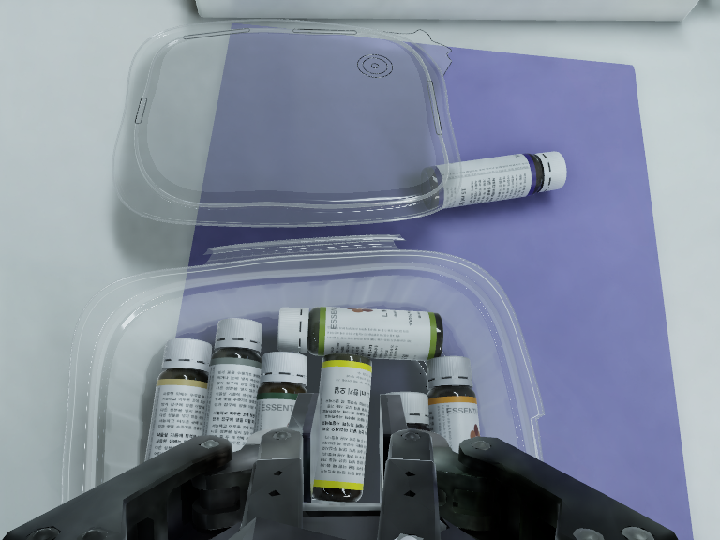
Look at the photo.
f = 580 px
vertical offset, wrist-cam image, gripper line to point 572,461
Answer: Offset is 0.050 m down.
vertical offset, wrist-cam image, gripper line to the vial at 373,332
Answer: Offset is 0.016 m up.
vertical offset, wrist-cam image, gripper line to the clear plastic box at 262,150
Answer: Offset is 0.102 m up.
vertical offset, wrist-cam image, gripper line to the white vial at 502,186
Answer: Offset is 0.085 m up.
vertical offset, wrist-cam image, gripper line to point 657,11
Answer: Offset is 0.200 m up.
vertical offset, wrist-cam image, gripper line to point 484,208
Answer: Offset is 0.073 m up.
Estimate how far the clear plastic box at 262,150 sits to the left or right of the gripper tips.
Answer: Just about 0.045 m to the left.
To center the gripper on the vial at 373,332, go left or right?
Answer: Right, judging by the image.
